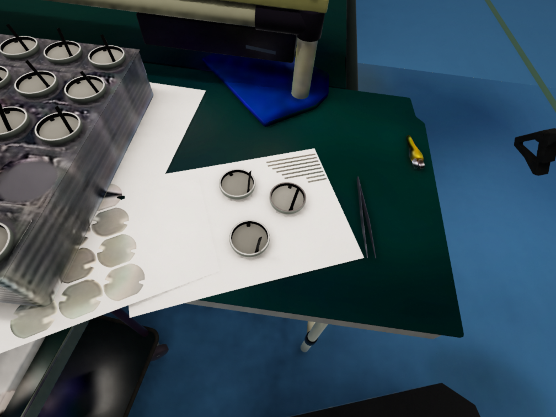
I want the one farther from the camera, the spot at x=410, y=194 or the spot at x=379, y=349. The spot at x=379, y=349.
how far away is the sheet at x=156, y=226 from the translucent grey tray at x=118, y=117 About 16.1 cm.
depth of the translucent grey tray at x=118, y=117 About 42.5 cm.
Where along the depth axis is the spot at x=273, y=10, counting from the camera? About 42.5 cm.
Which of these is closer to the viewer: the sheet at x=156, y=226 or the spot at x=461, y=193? The sheet at x=156, y=226.
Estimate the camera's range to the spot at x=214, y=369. About 102.2 cm.
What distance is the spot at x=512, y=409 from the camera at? About 101.2 cm.
